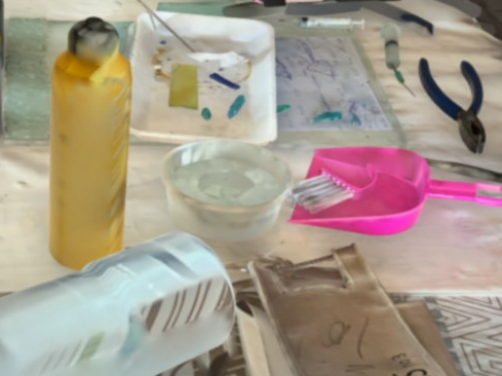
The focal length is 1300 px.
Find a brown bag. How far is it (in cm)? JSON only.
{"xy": [364, 375], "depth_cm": 90.6}
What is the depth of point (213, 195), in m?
1.174
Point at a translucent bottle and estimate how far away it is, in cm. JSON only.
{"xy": [5, 346], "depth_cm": 85.0}
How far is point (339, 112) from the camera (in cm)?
131.7
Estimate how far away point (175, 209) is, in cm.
112.9
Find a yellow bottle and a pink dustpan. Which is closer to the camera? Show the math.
Yellow bottle: at (77, 142), depth ≈ 99.5 cm
Pink dustpan: at (382, 218), depth ≈ 112.9 cm
Comparison: 99.5 < 112.9
Closer: yellow bottle
